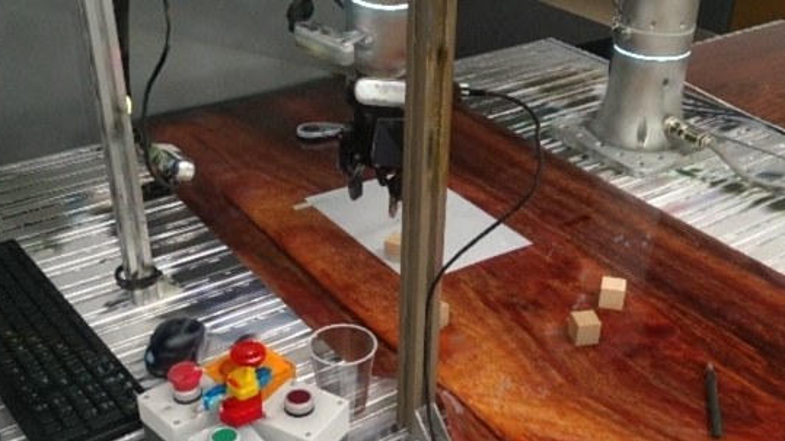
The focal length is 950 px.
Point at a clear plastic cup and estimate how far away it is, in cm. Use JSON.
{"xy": [332, 347], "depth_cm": 104.3}
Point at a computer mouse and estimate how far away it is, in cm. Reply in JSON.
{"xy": [166, 344], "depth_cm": 109.0}
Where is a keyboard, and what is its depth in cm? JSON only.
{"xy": [37, 380], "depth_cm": 104.7}
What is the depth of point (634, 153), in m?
1.588
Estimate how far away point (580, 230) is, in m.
1.395
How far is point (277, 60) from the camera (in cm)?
179.7
